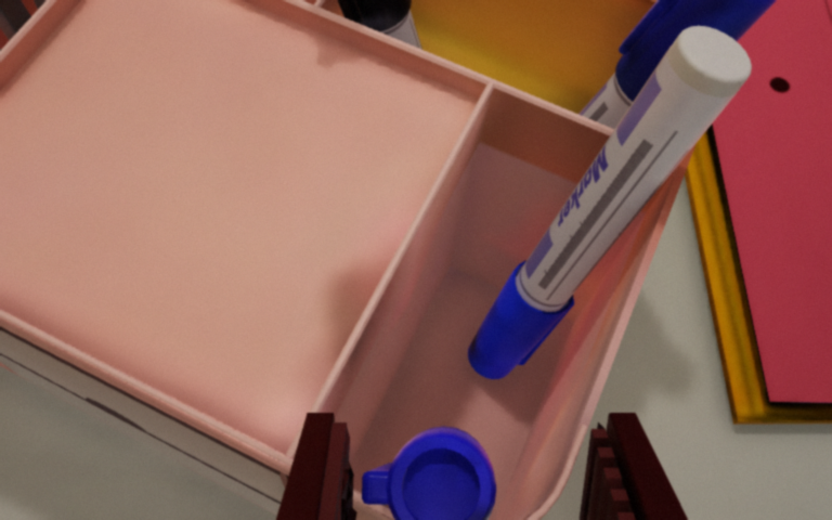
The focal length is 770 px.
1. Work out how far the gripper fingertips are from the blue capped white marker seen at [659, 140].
Around 7.4 cm to the blue capped white marker seen at [659, 140].
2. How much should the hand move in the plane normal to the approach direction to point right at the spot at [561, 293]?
The alignment correction needed for the spot at [561, 293] in the gripper's frame is 2.8 cm right and 1.4 cm down.
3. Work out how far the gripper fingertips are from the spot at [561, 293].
Around 8.5 cm to the spot at [561, 293].
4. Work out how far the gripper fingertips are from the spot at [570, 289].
Around 8.5 cm to the spot at [570, 289].
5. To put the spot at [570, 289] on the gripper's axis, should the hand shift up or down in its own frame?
In the gripper frame, pointing straight at the spot at [570, 289] requires the gripper to move down.
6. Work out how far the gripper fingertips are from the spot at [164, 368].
Around 6.8 cm to the spot at [164, 368].
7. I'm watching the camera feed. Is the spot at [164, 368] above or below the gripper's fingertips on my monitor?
The spot at [164, 368] appears above the gripper's fingertips in the photo.
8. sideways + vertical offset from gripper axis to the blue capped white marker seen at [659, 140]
The in-plane displacement from the gripper axis to the blue capped white marker seen at [659, 140] amounts to 3.9 cm right and 3.5 cm up.
